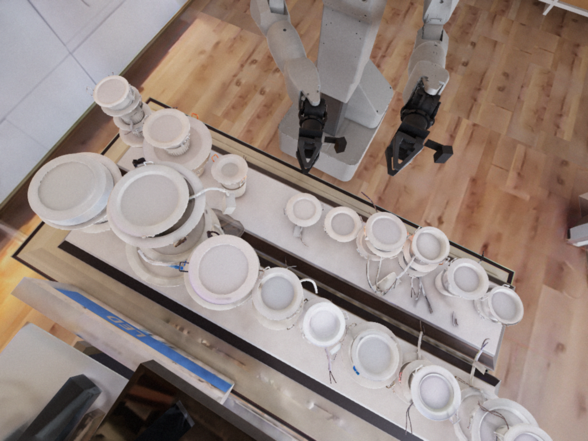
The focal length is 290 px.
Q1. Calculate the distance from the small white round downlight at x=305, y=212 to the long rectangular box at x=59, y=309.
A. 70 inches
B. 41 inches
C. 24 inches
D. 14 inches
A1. C

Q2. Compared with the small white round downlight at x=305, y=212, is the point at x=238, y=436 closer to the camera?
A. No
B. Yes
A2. B

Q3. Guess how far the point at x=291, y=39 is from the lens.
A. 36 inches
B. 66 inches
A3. A

